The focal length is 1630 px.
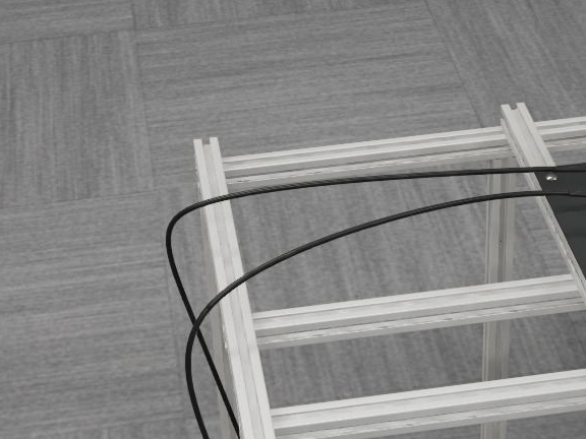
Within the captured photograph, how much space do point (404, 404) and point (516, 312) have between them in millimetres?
136

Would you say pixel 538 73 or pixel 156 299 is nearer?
pixel 156 299

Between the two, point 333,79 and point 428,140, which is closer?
point 428,140

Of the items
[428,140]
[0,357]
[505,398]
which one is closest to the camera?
[505,398]

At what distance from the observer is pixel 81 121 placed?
8.280 feet

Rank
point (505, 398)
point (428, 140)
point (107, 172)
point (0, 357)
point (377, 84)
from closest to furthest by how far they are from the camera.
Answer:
point (505, 398) → point (428, 140) → point (0, 357) → point (107, 172) → point (377, 84)

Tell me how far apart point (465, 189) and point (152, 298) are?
0.49 metres

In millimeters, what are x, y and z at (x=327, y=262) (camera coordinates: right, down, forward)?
(46, 58, 2191)

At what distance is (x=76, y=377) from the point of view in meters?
2.02

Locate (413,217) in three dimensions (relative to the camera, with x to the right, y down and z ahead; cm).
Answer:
(16.8, -0.2, 226.8)

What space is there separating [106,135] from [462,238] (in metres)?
0.60

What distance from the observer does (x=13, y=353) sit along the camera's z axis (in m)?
2.06

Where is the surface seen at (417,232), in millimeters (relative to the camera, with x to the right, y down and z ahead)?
(172, 18, 2239)

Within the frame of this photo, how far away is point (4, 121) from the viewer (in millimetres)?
2535

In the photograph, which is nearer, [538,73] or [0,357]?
[0,357]

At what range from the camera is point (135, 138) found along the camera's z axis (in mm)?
2475

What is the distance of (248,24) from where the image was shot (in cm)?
275.9

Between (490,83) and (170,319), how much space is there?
739 mm

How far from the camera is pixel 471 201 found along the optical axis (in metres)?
1.16

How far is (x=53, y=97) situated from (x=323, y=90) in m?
0.43

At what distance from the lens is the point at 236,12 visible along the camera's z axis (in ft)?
9.18

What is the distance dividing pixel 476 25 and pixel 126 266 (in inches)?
32.91

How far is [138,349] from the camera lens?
2059 mm
